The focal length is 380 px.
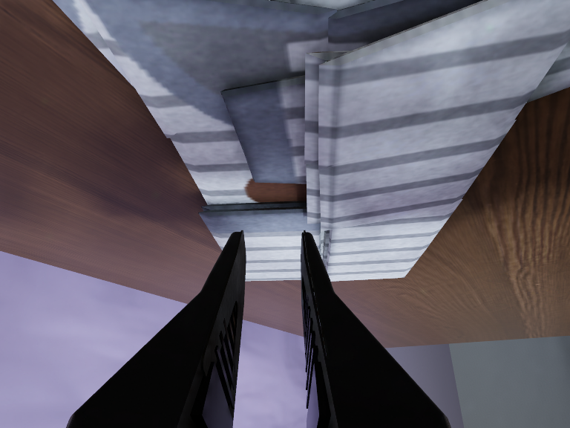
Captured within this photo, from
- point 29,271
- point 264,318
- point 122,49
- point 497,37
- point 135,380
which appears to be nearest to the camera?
point 135,380

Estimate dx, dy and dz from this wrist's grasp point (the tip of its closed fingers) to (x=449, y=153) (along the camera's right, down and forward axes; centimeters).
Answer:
(7.6, -3.7, 2.9)

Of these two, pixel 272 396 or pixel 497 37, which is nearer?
pixel 497 37

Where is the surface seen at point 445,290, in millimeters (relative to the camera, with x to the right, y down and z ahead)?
(190, 91, 444)

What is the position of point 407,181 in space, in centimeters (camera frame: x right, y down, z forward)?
(5.9, -1.6, 18.2)

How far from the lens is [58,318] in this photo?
0.37 m

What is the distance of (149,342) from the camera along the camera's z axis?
0.08 meters

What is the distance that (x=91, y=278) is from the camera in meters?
0.41

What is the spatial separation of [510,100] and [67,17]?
0.532 ft

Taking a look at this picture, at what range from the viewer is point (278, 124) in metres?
0.16

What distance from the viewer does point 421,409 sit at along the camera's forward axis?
0.07m

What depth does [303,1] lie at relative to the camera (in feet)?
0.40

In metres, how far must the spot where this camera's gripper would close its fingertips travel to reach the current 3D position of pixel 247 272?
0.20

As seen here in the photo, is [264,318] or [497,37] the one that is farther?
[264,318]

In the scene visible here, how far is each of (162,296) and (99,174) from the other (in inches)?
11.22

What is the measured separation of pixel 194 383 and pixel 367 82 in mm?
99

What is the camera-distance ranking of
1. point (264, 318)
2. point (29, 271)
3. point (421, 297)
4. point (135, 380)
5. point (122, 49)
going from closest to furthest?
point (135, 380) → point (122, 49) → point (29, 271) → point (421, 297) → point (264, 318)

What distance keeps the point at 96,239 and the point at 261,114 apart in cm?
22.3

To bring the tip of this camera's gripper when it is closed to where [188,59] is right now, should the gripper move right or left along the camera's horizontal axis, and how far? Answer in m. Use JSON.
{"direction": "left", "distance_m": 0.030}

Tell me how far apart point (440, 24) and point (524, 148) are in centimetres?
12.5

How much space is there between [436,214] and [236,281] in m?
0.16

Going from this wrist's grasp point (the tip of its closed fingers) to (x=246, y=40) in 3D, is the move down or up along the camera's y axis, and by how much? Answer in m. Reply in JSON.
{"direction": "up", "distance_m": 0.070}

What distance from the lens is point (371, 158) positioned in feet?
0.52

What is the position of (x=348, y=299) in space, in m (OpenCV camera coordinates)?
(0.082, 0.111, 0.485)

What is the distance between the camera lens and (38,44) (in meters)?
0.14

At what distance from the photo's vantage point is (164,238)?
30.9cm

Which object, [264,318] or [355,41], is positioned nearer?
[355,41]
